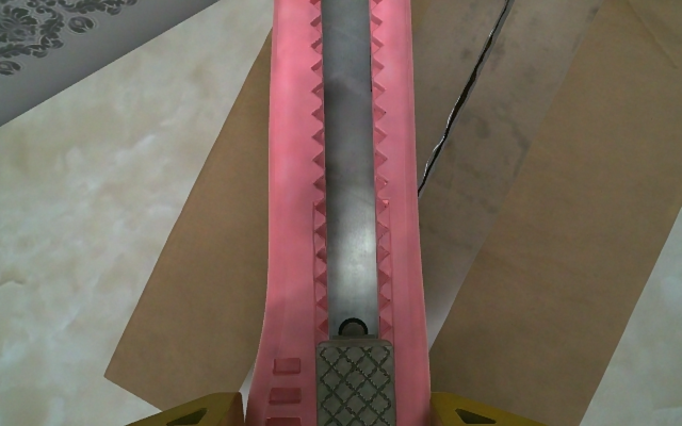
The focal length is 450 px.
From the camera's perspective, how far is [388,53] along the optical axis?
8.5 cm

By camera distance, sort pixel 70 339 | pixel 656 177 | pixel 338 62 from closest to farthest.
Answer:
pixel 338 62
pixel 656 177
pixel 70 339

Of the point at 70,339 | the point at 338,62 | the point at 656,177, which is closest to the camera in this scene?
the point at 338,62

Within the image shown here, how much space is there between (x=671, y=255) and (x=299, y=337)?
0.287 meters

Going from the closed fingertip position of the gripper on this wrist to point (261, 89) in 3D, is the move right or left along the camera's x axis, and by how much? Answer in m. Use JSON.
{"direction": "left", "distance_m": 0.025}

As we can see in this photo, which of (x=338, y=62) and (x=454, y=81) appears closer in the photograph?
(x=338, y=62)

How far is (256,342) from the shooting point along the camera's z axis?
138 mm

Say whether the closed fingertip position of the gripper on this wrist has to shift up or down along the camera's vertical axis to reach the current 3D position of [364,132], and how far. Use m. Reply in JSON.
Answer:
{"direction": "up", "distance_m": 0.056}

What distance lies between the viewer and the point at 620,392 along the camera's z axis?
0.273m

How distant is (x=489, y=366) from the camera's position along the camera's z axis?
0.418 ft

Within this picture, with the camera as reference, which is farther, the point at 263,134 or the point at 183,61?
the point at 183,61

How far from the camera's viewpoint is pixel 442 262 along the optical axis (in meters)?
0.132

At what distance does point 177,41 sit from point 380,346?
1.070ft

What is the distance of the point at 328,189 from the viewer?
0.089m

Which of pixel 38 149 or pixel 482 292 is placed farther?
pixel 38 149

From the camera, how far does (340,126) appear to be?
0.293 feet

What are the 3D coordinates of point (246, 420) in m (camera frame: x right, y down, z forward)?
(-0.017, 0.038, 0.082)

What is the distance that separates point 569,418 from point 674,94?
9.5 cm

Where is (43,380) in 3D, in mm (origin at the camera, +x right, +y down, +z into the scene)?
(-214, 121, 325)

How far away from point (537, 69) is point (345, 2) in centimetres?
7.2

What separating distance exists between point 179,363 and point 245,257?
0.039m

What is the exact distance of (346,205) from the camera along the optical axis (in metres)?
0.088

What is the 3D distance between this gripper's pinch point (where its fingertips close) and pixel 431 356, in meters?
0.047

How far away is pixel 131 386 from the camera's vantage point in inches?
5.60

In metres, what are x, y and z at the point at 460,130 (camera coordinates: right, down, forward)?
(0.036, -0.025, 0.135)

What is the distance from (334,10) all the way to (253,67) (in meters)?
0.064

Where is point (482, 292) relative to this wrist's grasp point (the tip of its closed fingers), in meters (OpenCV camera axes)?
(0.041, -0.017, 0.038)
